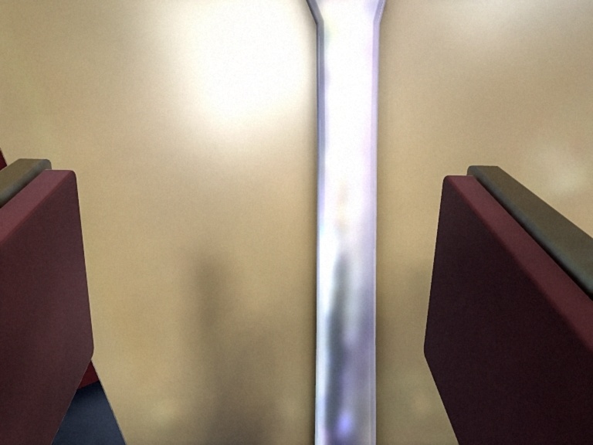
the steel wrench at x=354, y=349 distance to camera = 146 millimetres
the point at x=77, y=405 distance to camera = 1000 millimetres
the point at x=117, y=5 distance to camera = 146 millimetres
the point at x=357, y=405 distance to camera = 147 millimetres
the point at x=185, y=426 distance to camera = 152 millimetres
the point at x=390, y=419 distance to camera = 152 millimetres
